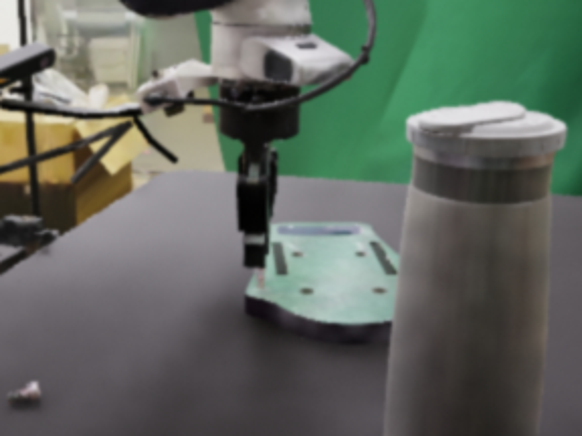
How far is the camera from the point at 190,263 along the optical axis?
0.854 metres

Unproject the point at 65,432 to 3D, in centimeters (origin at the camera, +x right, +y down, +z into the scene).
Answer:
(-16.3, 15.5, 53.4)

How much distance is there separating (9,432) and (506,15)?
906mm

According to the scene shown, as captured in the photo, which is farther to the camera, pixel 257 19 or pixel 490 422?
pixel 257 19

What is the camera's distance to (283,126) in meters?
0.659

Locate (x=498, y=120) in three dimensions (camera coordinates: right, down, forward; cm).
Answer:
(11.3, -5.4, 42.3)

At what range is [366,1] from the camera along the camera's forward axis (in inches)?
25.45

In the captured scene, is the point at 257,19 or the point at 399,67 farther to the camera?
the point at 399,67

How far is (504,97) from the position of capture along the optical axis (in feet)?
3.770

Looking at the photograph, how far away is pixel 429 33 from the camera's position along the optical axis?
1218mm

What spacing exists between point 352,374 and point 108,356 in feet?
0.686

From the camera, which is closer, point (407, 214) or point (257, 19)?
point (407, 214)

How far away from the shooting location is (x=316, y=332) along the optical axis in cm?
67.9

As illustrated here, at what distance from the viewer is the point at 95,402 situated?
573 millimetres

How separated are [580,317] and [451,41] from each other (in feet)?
1.913

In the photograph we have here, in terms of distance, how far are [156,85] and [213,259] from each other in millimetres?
307

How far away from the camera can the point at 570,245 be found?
0.939 metres
